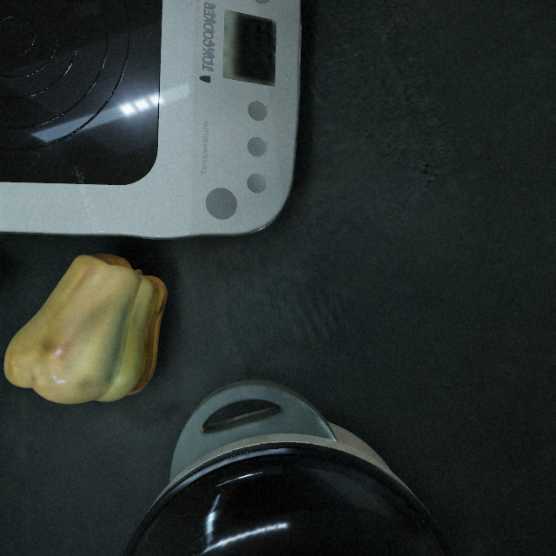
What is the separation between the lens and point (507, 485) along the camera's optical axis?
0.196 m

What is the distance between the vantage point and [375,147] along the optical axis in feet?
0.658

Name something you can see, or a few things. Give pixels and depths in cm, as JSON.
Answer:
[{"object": "toy bell pepper", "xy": [80, 360], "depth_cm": 15.4}, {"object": "cream pot", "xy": [193, 451], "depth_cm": 15.1}]

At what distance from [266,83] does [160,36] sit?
44 mm

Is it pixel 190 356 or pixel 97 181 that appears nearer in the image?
pixel 97 181

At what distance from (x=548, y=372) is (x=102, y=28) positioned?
238mm

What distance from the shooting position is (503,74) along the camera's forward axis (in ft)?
0.656

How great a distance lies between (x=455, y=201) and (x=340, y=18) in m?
0.100

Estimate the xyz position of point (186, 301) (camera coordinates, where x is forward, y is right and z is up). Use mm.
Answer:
(201, -42, -11)

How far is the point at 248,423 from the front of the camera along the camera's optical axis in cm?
15.2

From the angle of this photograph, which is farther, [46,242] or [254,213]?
[46,242]

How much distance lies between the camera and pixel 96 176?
0.553 ft

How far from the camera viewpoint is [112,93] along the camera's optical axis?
16.9cm

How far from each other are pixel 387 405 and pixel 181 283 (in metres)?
0.110

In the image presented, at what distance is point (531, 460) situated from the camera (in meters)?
0.196

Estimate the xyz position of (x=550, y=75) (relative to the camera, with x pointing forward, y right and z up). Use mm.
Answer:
(199, 125, 93)

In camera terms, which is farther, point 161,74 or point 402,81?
point 402,81

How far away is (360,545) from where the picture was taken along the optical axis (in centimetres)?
13.0
